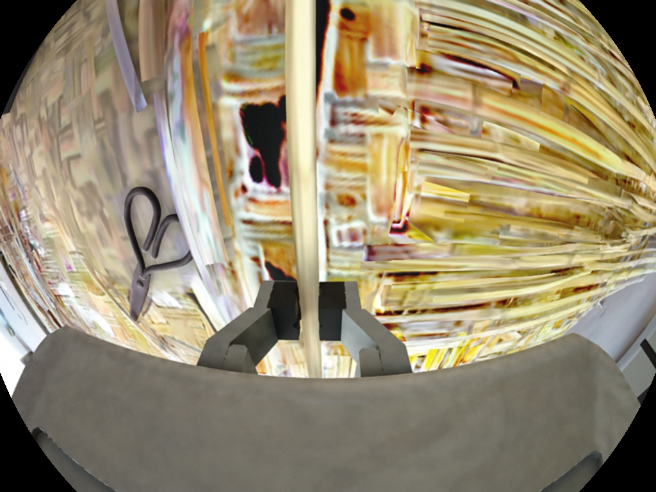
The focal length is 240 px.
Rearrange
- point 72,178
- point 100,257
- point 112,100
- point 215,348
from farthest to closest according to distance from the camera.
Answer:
point 100,257 → point 72,178 → point 112,100 → point 215,348

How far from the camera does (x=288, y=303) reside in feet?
0.262

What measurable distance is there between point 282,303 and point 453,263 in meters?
0.127

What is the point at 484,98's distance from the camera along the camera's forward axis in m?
0.100

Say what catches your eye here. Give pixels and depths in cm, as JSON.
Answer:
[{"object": "pale reed strip", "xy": [304, 163], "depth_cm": 6.5}, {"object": "dark scissors", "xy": [142, 279], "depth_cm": 16.7}, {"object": "yellow reeds", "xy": [359, 79], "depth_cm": 10.4}]

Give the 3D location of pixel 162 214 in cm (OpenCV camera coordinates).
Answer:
(-11.6, -2.2, 14.1)

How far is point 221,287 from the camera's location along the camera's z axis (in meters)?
0.173

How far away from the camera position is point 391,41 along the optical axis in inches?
3.64

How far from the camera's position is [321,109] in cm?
11.1

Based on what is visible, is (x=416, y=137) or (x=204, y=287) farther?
(x=204, y=287)

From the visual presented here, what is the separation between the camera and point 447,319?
0.188 m

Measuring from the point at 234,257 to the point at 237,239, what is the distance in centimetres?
1.5

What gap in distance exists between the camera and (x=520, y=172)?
0.388 feet

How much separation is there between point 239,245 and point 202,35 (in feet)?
0.429

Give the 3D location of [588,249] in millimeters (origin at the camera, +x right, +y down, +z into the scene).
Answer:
(242, 3, 131)

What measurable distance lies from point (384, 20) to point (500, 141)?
92mm

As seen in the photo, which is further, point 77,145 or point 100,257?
point 100,257

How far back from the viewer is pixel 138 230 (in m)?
0.147
